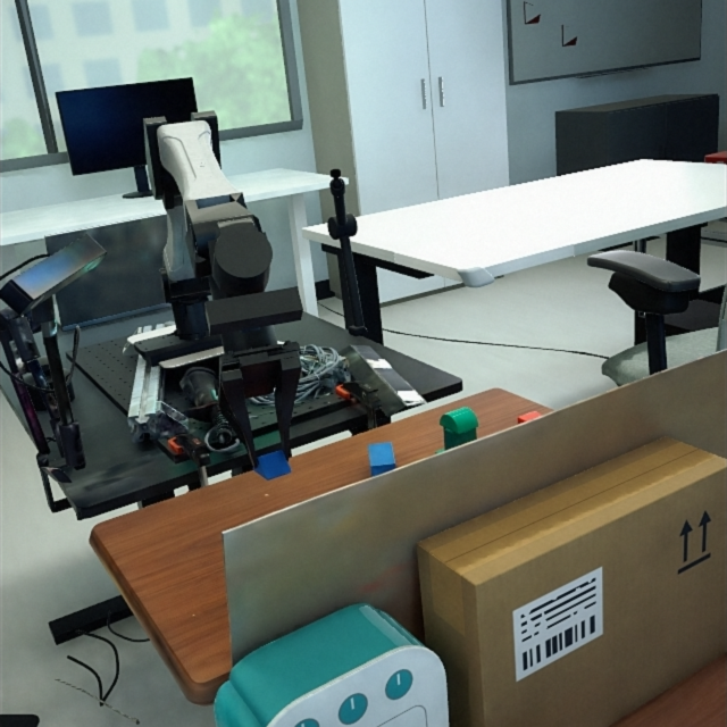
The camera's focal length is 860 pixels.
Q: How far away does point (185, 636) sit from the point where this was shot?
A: 30.3 inches
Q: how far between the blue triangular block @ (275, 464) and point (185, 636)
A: 8.1 inches
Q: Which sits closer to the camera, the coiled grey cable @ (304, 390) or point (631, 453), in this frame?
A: Point (631, 453)
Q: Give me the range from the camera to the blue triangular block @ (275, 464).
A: 35.8 inches
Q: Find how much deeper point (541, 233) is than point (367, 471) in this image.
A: 30.9 inches
